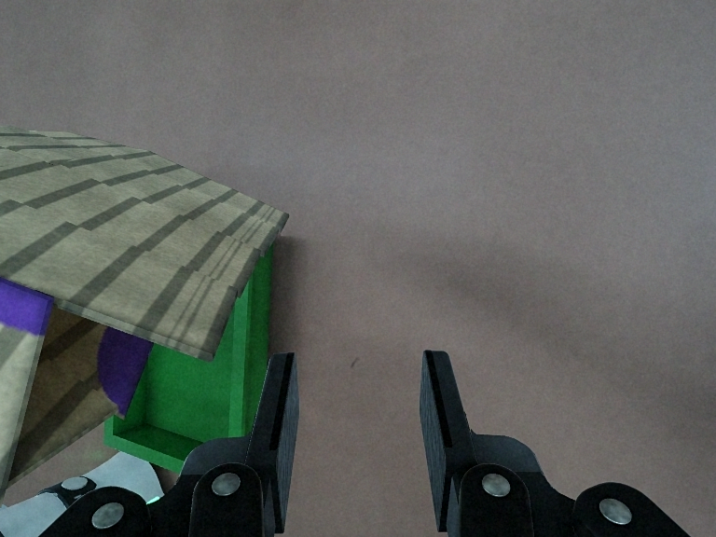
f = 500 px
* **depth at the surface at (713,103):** 19.2in
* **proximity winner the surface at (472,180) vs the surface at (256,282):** The surface at (472,180)
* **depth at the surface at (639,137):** 20.4in
